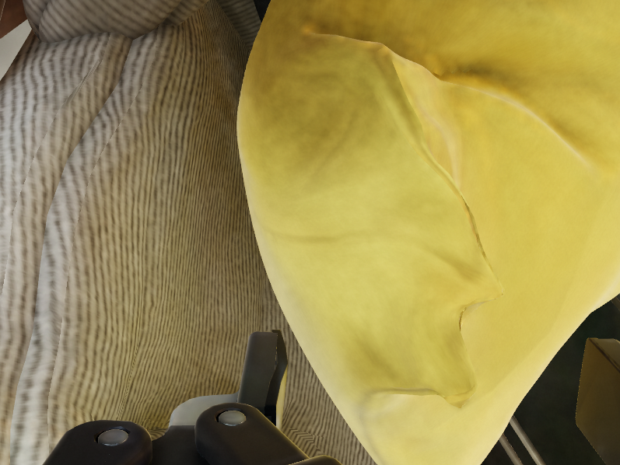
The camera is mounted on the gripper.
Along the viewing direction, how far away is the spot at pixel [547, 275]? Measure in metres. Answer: 0.291 metres
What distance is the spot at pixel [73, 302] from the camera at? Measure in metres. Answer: 0.250 metres
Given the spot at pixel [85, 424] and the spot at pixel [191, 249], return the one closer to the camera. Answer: the spot at pixel [85, 424]
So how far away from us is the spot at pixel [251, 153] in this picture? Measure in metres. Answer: 0.253 metres
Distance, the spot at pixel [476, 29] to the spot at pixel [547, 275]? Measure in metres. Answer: 0.101 metres
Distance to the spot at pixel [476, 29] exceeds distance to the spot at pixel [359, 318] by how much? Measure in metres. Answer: 0.084 metres
